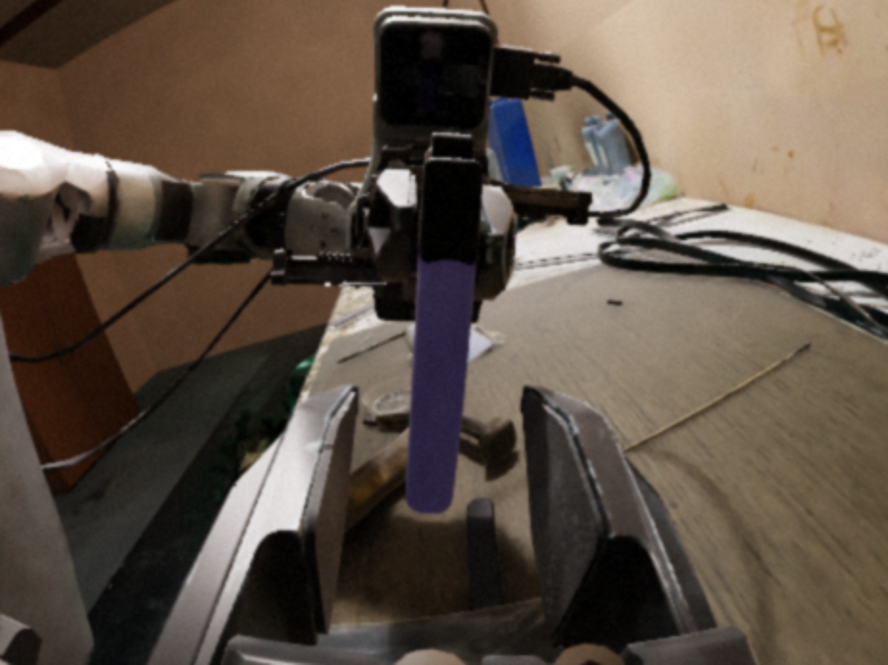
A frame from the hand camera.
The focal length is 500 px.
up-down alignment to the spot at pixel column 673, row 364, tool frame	12.1 centimeters down.
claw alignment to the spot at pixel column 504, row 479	5.4 centimeters right, 15.7 centimeters down.
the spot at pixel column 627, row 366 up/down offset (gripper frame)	13.3 centimeters down.
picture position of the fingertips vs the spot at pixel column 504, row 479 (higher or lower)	Higher.
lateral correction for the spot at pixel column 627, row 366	Right.
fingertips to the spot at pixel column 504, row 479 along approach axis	13.8 centimeters.
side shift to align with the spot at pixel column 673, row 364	20.2 centimeters right.
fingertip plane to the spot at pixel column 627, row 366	24.1 centimeters.
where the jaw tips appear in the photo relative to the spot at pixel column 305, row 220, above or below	Below.
